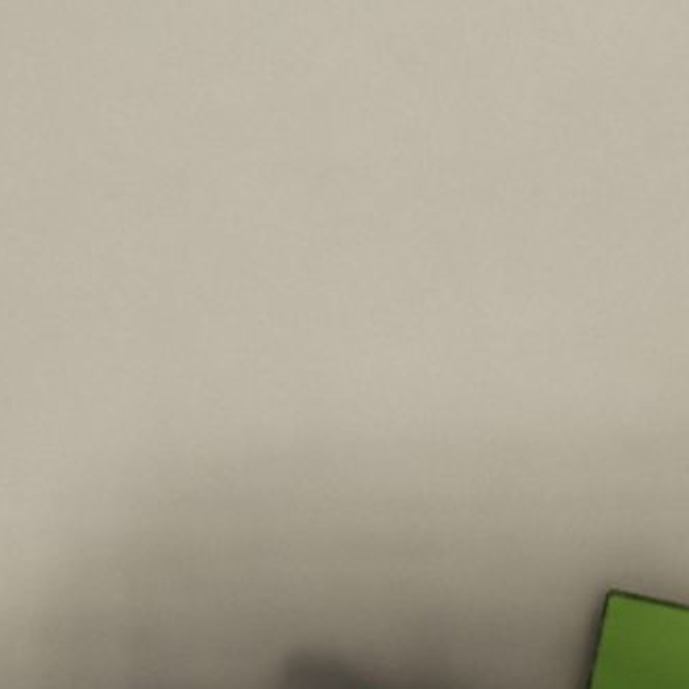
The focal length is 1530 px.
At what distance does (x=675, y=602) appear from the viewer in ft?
0.564

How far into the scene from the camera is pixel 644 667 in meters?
0.170

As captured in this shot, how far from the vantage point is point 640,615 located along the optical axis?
0.169m

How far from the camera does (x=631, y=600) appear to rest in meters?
0.170
